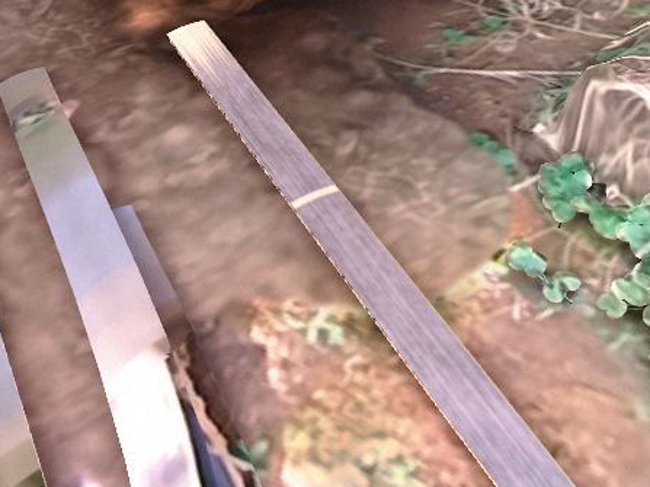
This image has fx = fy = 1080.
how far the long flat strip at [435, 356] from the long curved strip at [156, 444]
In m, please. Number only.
0.127
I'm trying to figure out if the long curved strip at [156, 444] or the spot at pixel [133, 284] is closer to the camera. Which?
long curved strip at [156, 444]
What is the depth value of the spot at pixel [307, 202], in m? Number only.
0.563
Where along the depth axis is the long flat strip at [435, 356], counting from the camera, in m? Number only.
0.476
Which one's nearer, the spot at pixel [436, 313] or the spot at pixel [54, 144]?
spot at pixel [436, 313]
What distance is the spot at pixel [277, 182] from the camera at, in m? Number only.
0.580
